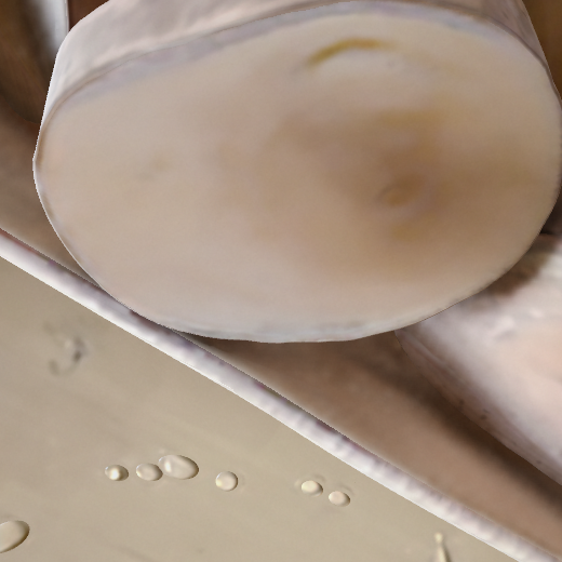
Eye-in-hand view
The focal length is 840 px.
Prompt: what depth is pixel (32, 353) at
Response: Its depth is about 0.214 m.

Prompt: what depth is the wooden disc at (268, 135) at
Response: Its depth is about 0.106 m.

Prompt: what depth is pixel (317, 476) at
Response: Its depth is about 0.223 m.

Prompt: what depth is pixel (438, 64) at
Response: Its depth is about 0.100 m.

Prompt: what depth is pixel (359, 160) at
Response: Its depth is about 0.110 m.

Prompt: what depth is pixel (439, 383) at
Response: Its depth is about 0.169 m.

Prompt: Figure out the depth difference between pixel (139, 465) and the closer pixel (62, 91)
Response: Approximately 0.120 m.

